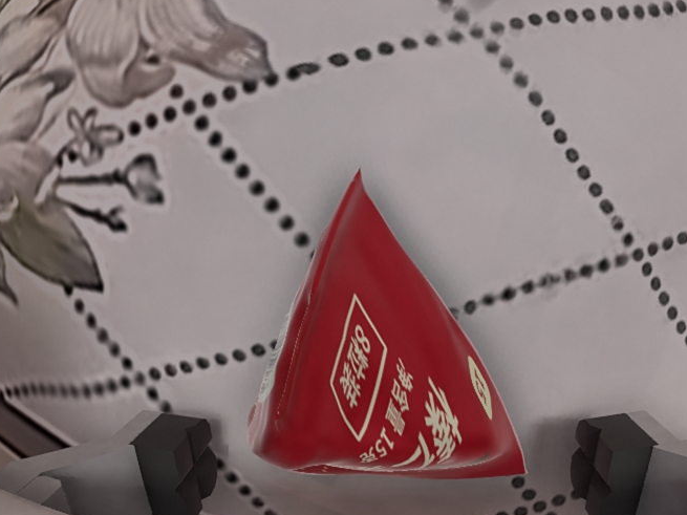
pixel 500,222 depth: 95 mm
pixel 64,41 distance from pixel 478,460: 133 mm
the red triangular snack pack at 344,384 z-depth: 66 mm
measured depth of pixel 64,41: 92 mm
spatial distance pixel 19,142 to the red triangular snack pack at 344,384: 104 mm
depth to pixel 148,93: 93 mm
depth of pixel 39,30: 92 mm
measured distance pixel 13,56 to pixel 500,222: 134 mm
